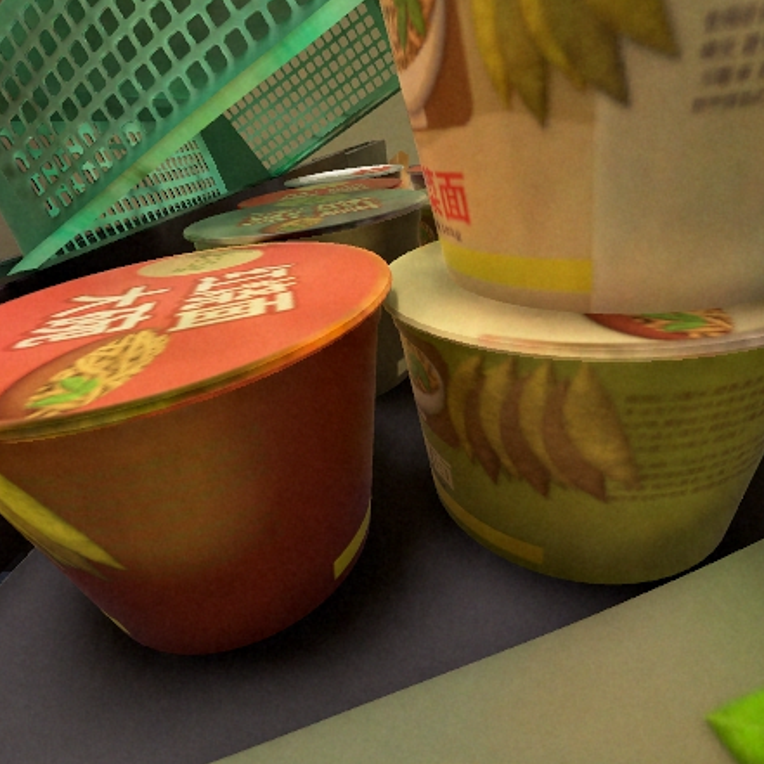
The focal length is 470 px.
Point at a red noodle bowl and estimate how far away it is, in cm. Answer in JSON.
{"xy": [118, 473], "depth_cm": 9.9}
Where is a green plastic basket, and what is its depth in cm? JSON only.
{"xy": [113, 28], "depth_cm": 27.4}
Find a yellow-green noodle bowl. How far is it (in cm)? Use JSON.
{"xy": [591, 437], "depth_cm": 12.0}
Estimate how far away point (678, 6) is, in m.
0.08
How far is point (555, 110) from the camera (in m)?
0.10
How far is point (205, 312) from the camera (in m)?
0.14
